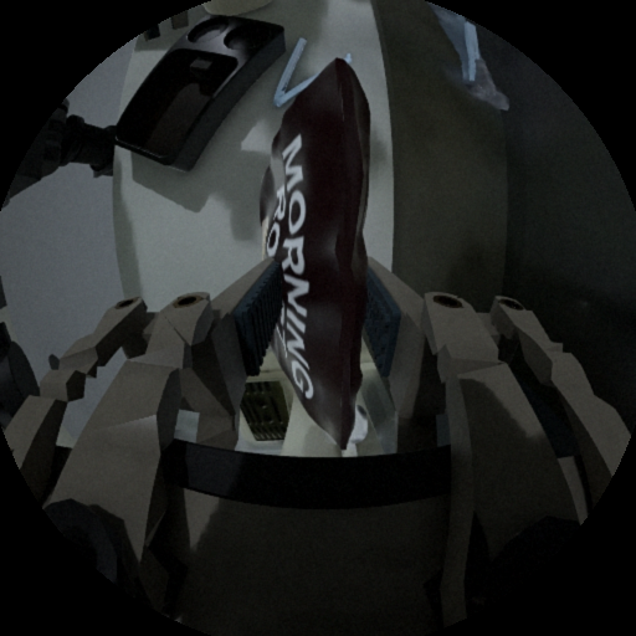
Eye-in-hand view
Q1. How far ahead along the tool axis is the black tray at (153, 121) from the TCP?
A1. 204 mm

Q2. Which direction and how far sideways to align the fingertips with the black tray at (153, 121)?
A2. 253 mm left

Q3. The open blue bag clip at (278, 96) is the target. How far do I shift sideways and vertically to align?
A3. 55 mm left, 197 mm up

Q4. please estimate depth for the open blue bag clip at (278, 96)
A4. 198 mm

